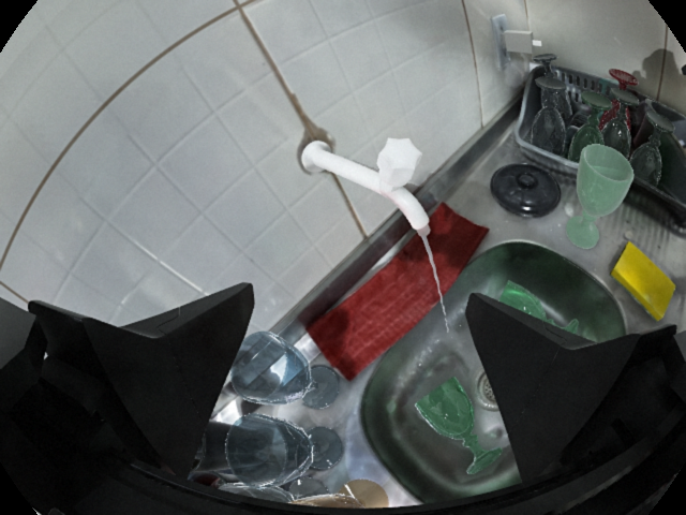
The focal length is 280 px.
Centering the claw on the blue goblet @ x=252, y=452 means moving it 11.2 centimetres left and 23.9 centimetres down.
The arm's lateral step to align the jaws with the red dish cloth @ x=378, y=308 is 4.1 centimetres right.
The approach depth from the fingertips to the red dish cloth @ x=378, y=308 is about 26.9 centimetres.
Projected onto the approach axis, the distance from the fingertips to the green goblet @ x=442, y=413 comes to 14.9 centimetres.
To line the gripper up with the light green goblet @ x=614, y=174, it should move 37.5 centimetres right and 8.0 centimetres up.
The end effector points straight at the white wall tap @ x=370, y=178 after shifting 1.2 centimetres right and 3.7 centimetres up.
Aligning the fingers with the red dish cloth @ x=378, y=308, as seen in the wrist camera, takes a vertical move of 16.5 centimetres down.
